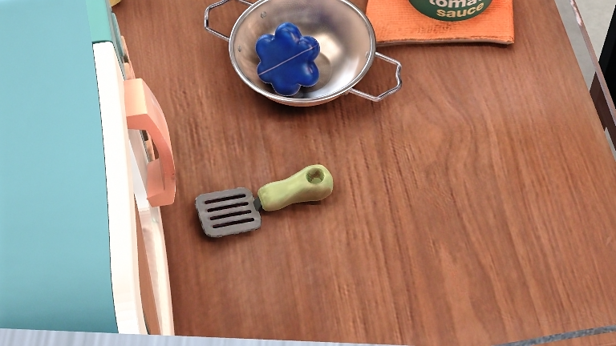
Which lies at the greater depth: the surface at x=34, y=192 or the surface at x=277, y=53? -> the surface at x=277, y=53
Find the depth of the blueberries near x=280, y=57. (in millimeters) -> around 739mm
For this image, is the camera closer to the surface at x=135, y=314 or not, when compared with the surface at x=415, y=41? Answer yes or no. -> yes
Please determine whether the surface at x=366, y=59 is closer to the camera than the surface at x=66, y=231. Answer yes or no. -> no
